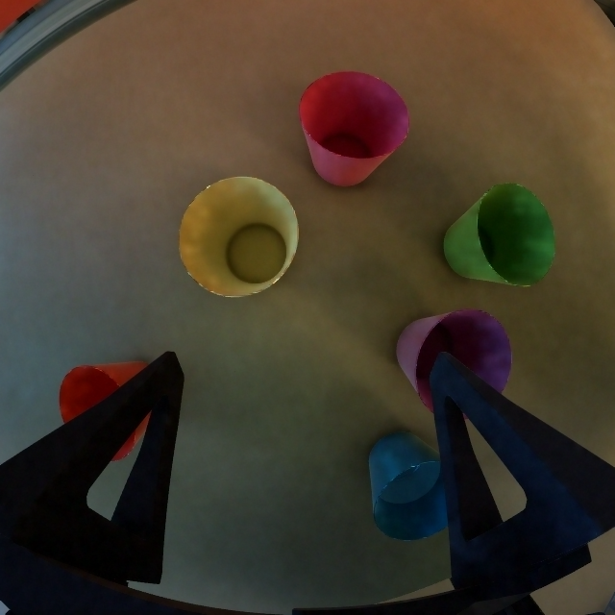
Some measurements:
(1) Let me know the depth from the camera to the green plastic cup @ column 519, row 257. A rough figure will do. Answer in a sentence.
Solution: The camera is 22 cm from the green plastic cup @ column 519, row 257.
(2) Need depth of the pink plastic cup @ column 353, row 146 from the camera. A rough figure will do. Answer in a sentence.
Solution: I'd say 26 cm.
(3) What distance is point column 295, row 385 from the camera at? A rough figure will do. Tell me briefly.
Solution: Depth: 27 cm.
